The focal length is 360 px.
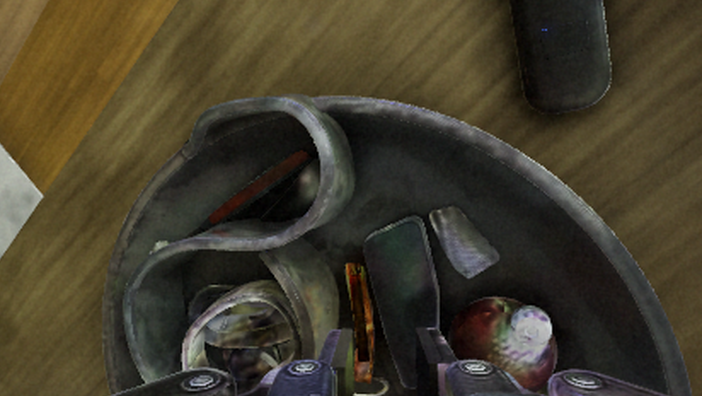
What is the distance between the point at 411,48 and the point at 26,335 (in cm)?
34.1

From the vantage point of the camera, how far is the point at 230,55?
202 millimetres

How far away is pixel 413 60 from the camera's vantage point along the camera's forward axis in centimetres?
17.5

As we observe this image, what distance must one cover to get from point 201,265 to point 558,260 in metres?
0.18

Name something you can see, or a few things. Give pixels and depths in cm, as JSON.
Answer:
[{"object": "small grey tapered slab", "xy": [459, 238], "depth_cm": 16.7}, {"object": "small black remote", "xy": [546, 28], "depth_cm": 14.5}, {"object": "dark elongated block", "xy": [391, 272], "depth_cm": 16.9}]

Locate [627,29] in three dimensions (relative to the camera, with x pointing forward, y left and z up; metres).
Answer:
(0.147, -0.120, 0.073)

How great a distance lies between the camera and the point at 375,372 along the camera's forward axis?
201 mm

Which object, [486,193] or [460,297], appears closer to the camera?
[486,193]

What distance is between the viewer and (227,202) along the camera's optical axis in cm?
19.1

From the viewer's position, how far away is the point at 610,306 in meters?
0.14

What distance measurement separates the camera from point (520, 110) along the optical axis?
16.5 cm

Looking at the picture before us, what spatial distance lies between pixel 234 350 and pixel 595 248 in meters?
0.19

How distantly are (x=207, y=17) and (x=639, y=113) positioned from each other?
0.22 metres

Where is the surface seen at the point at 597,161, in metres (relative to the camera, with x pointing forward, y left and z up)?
(0.159, -0.114, 0.017)

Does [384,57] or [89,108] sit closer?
[384,57]

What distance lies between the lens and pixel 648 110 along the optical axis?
0.492 ft

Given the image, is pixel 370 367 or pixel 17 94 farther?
pixel 17 94

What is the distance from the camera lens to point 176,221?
20.5 centimetres
